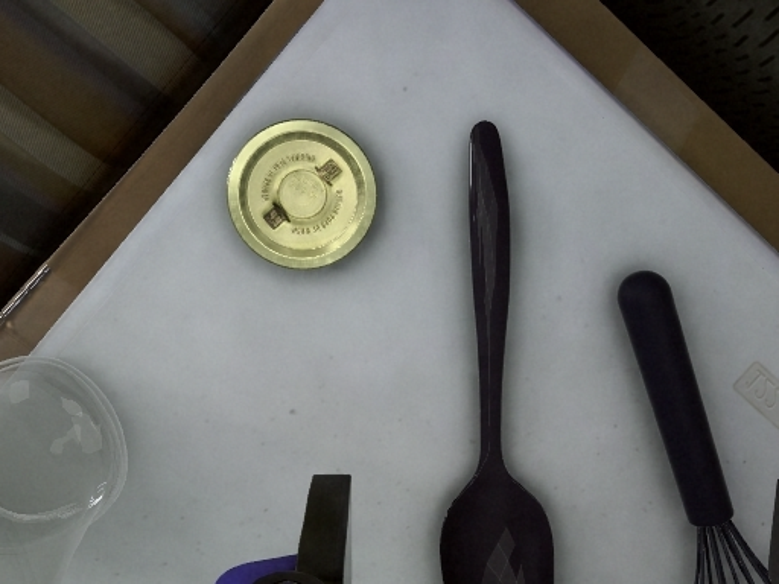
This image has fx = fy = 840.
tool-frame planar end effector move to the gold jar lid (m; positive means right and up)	(-0.067, 0.050)
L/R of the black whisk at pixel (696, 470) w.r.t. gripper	right
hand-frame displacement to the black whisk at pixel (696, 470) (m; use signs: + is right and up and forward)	(0.108, -0.082, 0.202)
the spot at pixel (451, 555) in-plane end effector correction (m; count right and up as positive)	(-0.002, -0.127)
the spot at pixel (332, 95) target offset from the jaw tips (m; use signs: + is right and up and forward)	(-0.056, 0.085, 0.224)
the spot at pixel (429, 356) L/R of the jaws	left
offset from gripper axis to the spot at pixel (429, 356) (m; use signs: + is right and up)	(-0.012, -0.034)
